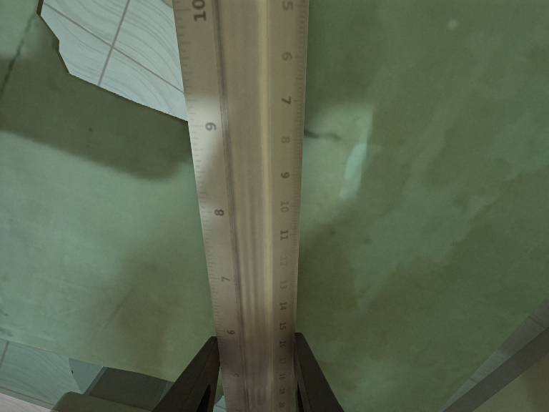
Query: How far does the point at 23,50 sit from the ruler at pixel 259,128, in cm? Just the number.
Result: 11.1
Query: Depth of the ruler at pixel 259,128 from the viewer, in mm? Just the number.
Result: 59
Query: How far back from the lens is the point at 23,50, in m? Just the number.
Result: 0.090
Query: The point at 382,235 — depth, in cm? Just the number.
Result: 11.8
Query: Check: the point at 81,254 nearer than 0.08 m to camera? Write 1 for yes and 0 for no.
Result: 0
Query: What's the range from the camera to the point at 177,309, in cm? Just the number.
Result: 13.0
